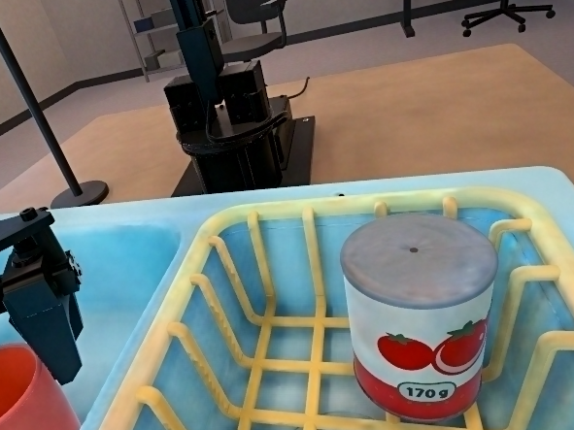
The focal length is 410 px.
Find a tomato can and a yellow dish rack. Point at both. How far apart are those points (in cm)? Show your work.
Tomato can: at (415, 327), depth ≈ 11.8 cm
Yellow dish rack: at (134, 391), depth ≈ 12.0 cm
Gap in the image plane ≈ 8.4 cm
Depth gap = 12.0 - 11.8 = 0.2 cm
Straight-line distance = √(gap in the image plane² + depth gap²) = √(8.4² + 0.2²) = 8.4 cm
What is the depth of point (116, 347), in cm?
22.8
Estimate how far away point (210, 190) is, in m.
0.41
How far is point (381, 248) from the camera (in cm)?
13.3
